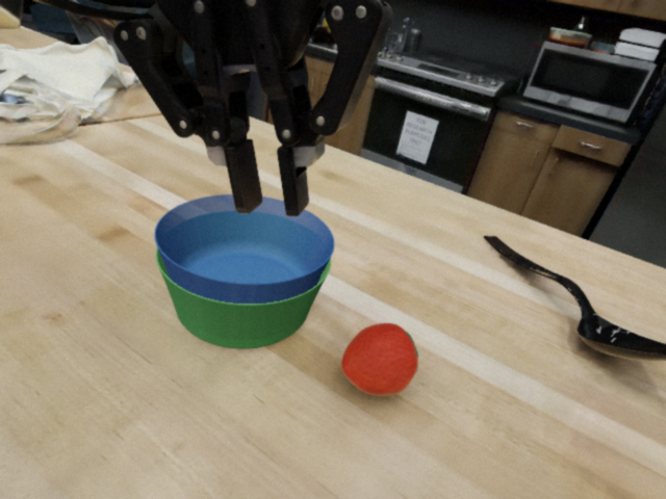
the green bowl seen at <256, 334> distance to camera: 0.267 meters.
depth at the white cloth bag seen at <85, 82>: 0.612 meters.
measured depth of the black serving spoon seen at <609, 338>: 0.348 meters.
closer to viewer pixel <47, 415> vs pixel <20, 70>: Pixel <47, 415>.
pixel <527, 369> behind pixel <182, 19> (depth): 0.114 meters.
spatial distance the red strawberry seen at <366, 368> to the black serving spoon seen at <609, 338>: 0.239 meters.
